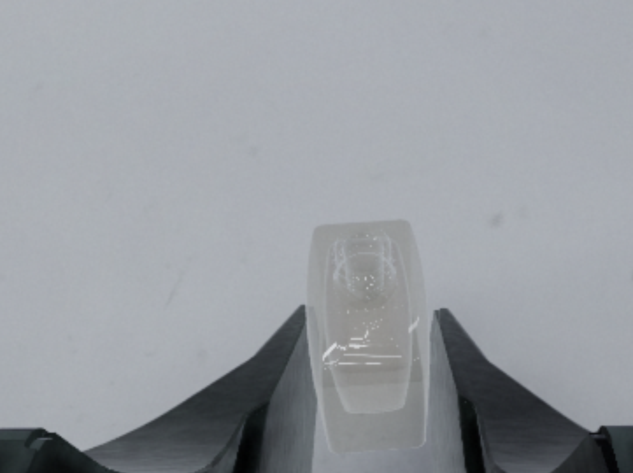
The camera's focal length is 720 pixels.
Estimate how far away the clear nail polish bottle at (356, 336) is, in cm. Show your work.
True span ≈ 2.0 cm
Edges: (308, 340), (429, 331)
Span in the image = √((429 - 308)² + (340 - 331)²) = 121 px
Distance = focal length × true span / span in the image = 720 × 2.0 / 121 = 11.9 cm
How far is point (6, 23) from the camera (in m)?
0.30
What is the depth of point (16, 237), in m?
0.23
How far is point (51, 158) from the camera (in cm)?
25.1
